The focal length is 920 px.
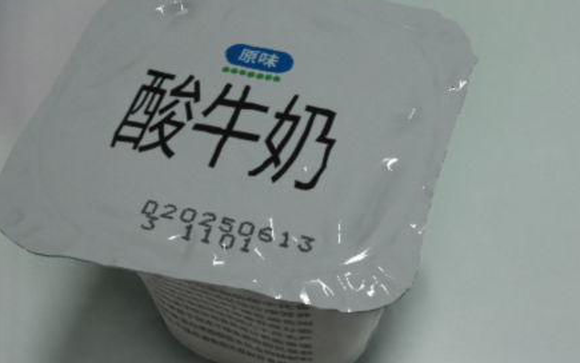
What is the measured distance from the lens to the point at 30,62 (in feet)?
0.803

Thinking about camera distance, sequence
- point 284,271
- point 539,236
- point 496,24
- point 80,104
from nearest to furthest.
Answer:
point 284,271, point 80,104, point 539,236, point 496,24

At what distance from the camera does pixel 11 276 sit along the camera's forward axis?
208 millimetres

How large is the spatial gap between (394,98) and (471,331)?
0.065 m

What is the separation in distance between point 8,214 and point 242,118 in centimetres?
3.9

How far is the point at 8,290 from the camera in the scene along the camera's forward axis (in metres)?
0.206

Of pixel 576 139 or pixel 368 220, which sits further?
pixel 576 139

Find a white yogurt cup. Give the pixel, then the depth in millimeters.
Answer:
[282, 167], 144 millimeters

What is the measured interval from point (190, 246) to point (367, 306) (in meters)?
0.028

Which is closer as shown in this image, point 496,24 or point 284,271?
point 284,271

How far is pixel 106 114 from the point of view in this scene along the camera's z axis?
0.153 m

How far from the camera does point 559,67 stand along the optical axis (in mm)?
231

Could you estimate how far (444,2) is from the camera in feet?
0.810

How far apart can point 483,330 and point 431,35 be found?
0.225 feet

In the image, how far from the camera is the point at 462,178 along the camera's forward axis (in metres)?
0.214

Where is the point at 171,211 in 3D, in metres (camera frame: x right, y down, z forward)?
(-0.018, 0.005, 0.141)

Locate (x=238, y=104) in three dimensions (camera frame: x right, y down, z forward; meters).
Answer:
(-0.009, -0.013, 0.152)

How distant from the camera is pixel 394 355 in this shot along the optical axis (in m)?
0.191
